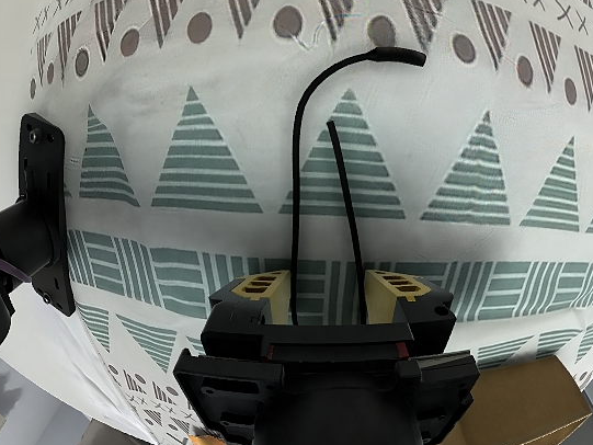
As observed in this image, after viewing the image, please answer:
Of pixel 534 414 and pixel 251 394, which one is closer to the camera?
pixel 251 394

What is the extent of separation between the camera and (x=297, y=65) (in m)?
0.12

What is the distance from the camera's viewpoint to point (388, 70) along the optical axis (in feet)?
0.41

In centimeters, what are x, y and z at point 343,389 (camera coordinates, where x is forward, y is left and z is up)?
(6.8, -1.3, -4.7)

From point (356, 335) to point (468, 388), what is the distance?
4.4cm

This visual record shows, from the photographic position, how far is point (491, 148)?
0.13 metres

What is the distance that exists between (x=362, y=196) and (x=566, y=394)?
27.2 centimetres

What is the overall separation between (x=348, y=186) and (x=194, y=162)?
0.282ft

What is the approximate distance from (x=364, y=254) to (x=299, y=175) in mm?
62

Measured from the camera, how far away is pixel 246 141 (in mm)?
141

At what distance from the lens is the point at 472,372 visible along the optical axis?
67mm

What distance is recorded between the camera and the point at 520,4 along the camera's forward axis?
0.09 metres

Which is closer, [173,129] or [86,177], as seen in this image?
[173,129]

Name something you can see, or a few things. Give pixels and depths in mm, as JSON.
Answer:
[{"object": "black cord", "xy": [421, 57], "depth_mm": 112}]

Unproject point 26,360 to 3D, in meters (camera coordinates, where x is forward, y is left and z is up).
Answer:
(0.355, 0.597, -0.286)

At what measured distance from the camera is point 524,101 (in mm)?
116

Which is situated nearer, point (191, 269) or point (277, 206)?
point (277, 206)

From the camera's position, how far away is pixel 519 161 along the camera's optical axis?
0.438 feet
